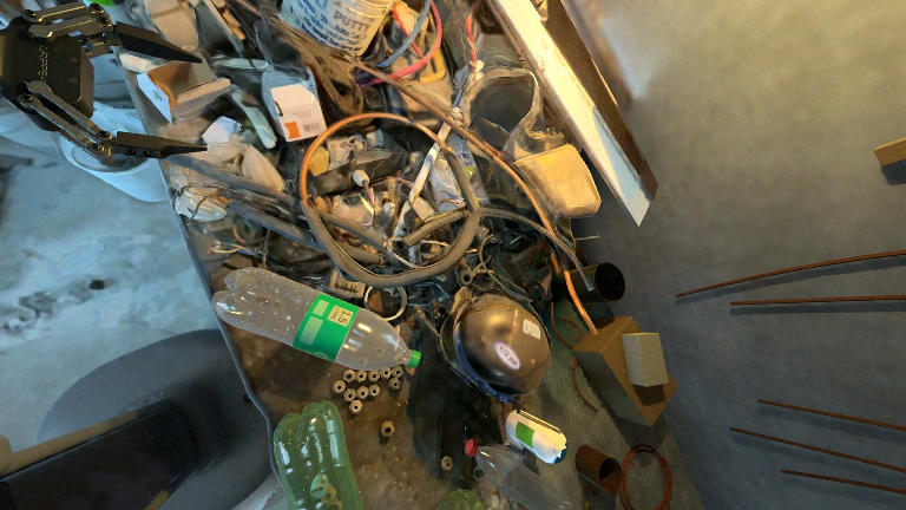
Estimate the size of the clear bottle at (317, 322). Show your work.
Physical size ≈ 31.5 cm
Opposite edges: (228, 290), (411, 356)
Size in the image = sqrt((411 - 228)^2 + (356 - 290)^2) = 195 px
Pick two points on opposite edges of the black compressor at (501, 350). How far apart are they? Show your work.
Physical size ≈ 18.3 cm
Opposite edges: (443, 321), (536, 368)
Size in the image = sqrt((536 - 443)^2 + (368 - 321)^2) = 104 px
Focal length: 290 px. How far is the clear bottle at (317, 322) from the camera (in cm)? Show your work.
Distance = focal length * physical size / size in the image = 290 * 31.5 / 195 = 46.8 cm
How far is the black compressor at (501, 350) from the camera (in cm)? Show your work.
Distance = focal length * physical size / size in the image = 290 * 18.3 / 104 = 51.0 cm
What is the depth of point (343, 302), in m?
0.519
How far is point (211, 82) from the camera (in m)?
0.506
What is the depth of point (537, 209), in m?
0.536
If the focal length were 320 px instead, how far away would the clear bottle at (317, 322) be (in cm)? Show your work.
Distance = focal length * physical size / size in the image = 320 * 31.5 / 195 = 51.7 cm
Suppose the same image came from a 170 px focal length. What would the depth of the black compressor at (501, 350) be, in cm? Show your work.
Distance = focal length * physical size / size in the image = 170 * 18.3 / 104 = 29.9 cm
